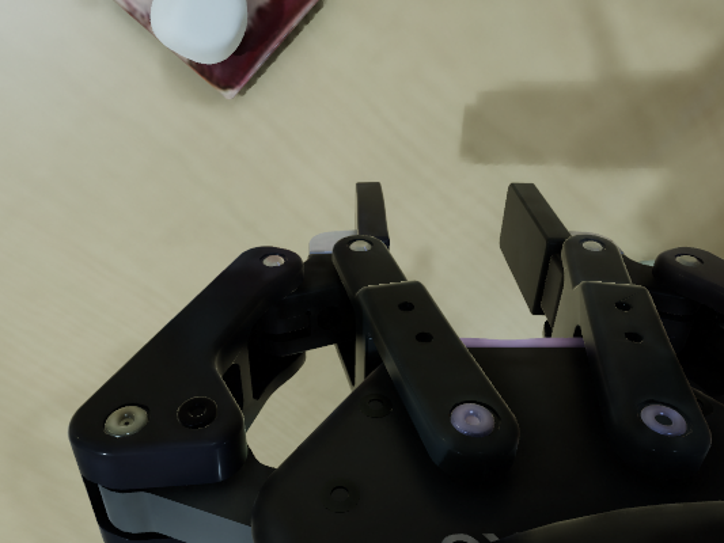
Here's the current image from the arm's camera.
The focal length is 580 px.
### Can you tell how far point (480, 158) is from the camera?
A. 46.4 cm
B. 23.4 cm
B. 23.4 cm

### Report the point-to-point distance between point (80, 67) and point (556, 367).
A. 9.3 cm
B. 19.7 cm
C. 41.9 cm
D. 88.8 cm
B. 19.7 cm

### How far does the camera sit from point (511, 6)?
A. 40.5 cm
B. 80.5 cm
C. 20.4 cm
C. 20.4 cm

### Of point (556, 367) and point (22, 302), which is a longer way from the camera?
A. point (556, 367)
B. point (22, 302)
B. point (22, 302)

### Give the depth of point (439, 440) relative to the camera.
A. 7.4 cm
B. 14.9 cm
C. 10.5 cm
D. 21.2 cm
A. 7.4 cm

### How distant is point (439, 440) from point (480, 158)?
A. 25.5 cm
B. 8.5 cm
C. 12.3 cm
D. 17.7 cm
D. 17.7 cm

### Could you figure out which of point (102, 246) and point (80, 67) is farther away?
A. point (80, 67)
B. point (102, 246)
B. point (102, 246)

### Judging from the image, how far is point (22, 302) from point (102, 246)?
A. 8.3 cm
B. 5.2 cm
B. 5.2 cm

